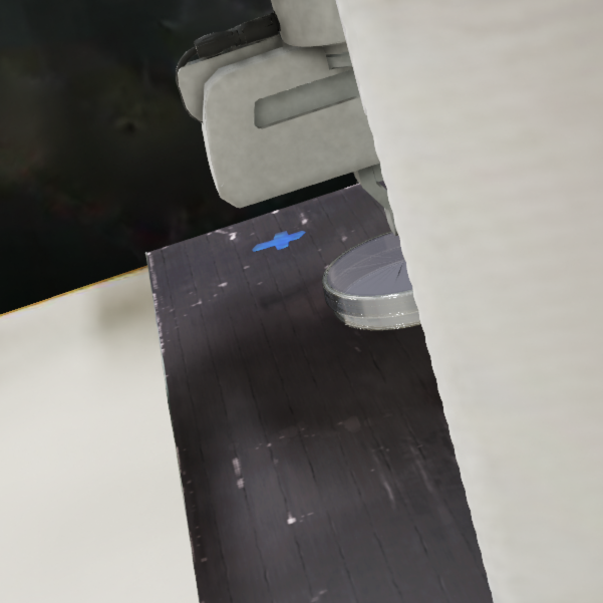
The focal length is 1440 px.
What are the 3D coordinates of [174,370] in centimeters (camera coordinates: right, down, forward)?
(-7.0, 3.8, 79.4)

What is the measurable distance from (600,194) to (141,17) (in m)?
1.147

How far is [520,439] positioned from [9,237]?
46.84 inches

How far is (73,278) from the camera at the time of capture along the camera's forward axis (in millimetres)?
1557

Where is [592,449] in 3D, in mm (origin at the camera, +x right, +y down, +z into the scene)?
(80, 41, 405)

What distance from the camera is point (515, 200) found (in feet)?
1.231

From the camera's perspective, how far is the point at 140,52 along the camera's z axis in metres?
1.476

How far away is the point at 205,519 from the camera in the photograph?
2.105 ft

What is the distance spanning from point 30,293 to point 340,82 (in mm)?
868

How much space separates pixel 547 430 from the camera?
40.3 centimetres

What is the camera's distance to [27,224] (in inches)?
60.13

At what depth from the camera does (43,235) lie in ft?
5.033

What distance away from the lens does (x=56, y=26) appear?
1.455 m

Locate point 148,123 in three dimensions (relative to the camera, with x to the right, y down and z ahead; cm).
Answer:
(-16.0, -18.7, 150.6)

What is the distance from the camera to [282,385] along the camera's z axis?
0.741 m
